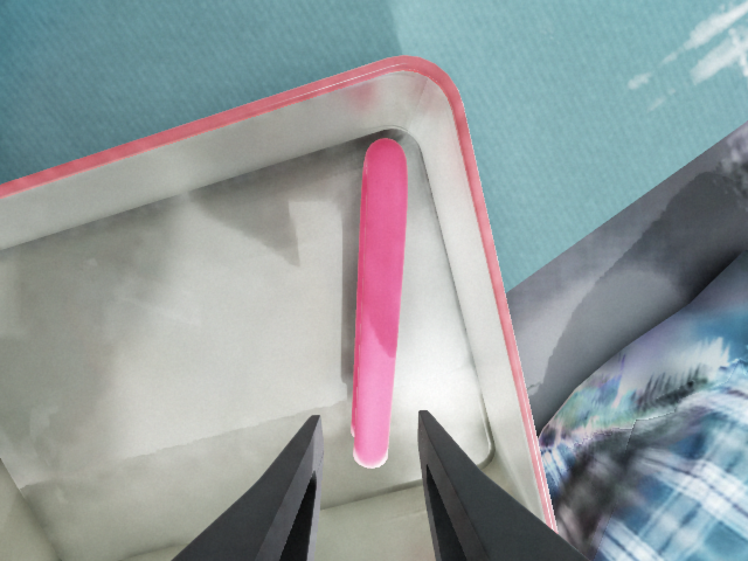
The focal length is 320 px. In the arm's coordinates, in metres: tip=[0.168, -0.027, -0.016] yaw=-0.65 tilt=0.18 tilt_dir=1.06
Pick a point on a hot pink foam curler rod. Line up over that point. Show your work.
Hot pink foam curler rod: pixel (376, 343)
Where the gripper would land: (370, 394)
Offset right in the picture ≈ 0.003 m
Offset up in the picture ≈ 0.021 m
Picture right, in the arm's axes = (cos(yaw), sin(yaw)) = (cos(-0.65), sin(-0.65)) = (0.796, -0.605)
Picture up, in the arm's axes = (-sin(yaw), cos(yaw)) = (0.605, 0.796)
Move = offset right × picture right + offset up × picture up = 0.003 × (0.796, -0.605) + 0.021 × (0.605, 0.796) = (0.015, 0.015) m
Goal = tip + move = (0.168, -0.027) + (0.015, 0.015) = (0.183, -0.012) m
Length of the move = √(0.015² + 0.015²) = 0.021 m
Lined up before moving (within 0.02 m)? 0.021 ≥ 0.02, so no
